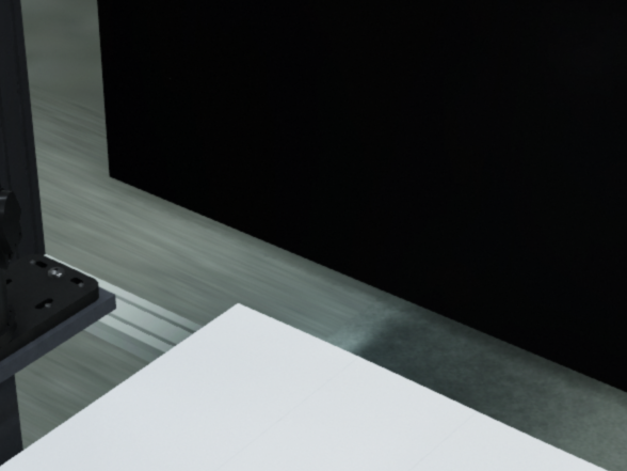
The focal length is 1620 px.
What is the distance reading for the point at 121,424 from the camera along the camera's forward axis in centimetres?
101.9

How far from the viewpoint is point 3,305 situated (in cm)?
106.9

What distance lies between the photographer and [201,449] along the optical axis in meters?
0.999

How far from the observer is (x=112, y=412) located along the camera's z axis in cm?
102.9

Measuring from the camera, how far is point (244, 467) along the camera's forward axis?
3.229 ft

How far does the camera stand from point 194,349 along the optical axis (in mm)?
1090

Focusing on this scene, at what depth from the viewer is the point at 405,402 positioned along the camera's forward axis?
41.04 inches

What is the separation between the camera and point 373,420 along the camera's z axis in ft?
3.365

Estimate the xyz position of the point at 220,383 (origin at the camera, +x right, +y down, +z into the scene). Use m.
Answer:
(-0.061, 0.097, 1.057)

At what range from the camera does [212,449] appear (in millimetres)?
999
